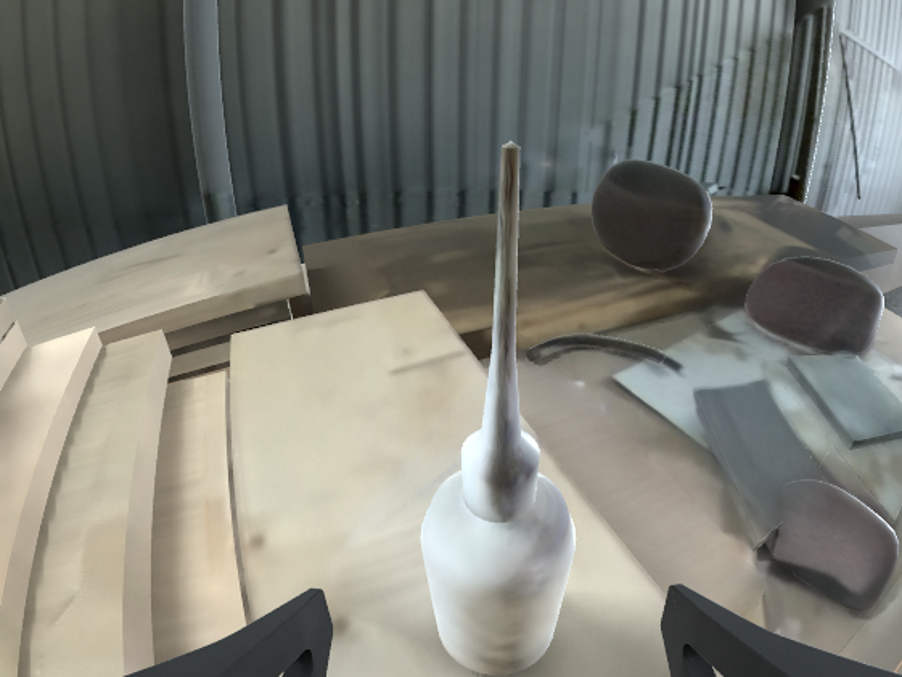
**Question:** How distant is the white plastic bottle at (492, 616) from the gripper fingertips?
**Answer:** 0.010 m

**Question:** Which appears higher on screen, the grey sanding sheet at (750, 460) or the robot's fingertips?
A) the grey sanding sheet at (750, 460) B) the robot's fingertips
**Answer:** A) the grey sanding sheet at (750, 460)

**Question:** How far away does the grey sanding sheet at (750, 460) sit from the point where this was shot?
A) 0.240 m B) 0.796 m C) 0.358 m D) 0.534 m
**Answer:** C) 0.358 m

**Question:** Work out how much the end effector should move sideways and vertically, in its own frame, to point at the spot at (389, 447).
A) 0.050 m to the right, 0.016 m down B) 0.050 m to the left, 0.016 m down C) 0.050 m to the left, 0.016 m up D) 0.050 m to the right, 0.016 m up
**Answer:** B) 0.050 m to the left, 0.016 m down

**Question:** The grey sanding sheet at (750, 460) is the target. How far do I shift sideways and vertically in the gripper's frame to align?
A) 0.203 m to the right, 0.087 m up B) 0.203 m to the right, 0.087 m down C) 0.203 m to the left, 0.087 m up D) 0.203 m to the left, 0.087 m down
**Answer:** B) 0.203 m to the right, 0.087 m down

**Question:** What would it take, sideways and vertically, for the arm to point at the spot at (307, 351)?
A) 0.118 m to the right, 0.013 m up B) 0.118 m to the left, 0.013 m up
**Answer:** B) 0.118 m to the left, 0.013 m up

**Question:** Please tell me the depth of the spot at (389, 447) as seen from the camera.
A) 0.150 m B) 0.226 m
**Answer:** B) 0.226 m

